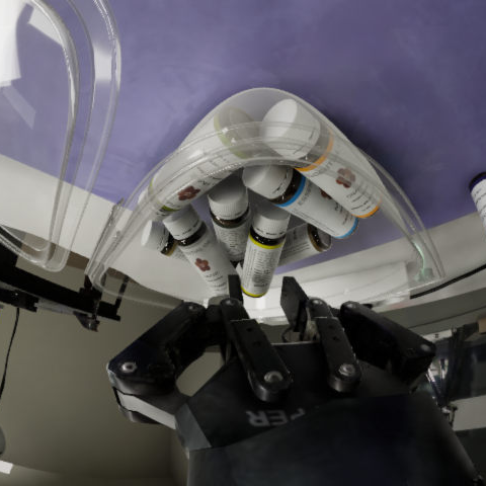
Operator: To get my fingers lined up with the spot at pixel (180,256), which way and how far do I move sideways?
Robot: 5.6 cm to the left
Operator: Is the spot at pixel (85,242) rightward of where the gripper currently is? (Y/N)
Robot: N
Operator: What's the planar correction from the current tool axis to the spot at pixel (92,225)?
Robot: 14.1 cm to the left, 3.6 cm up
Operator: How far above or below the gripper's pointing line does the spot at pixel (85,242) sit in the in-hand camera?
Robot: 1.2 cm up
